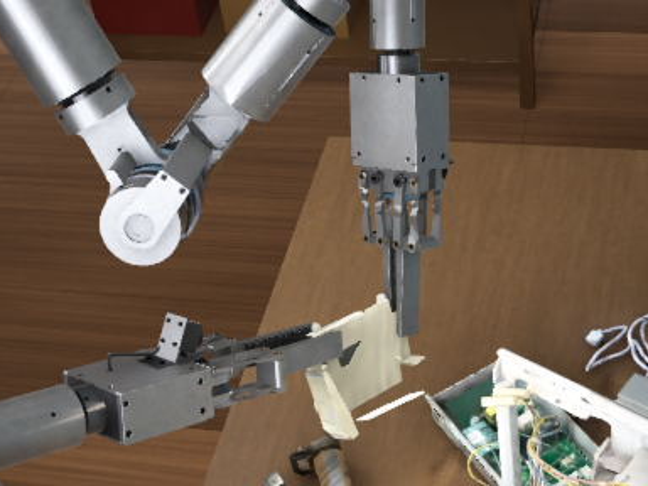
Work out how far point (471, 328) is from the cream plastic plate located at (338, 385). [cm] Just the number. Answer: 34
what is distance of the microwave oven located at (645, 449) to the camera
[cm] Just the number. Answer: 105
400 centimetres — is the white cable located at (594, 336) closer than that to the camera? Answer yes or no. Answer: Yes.
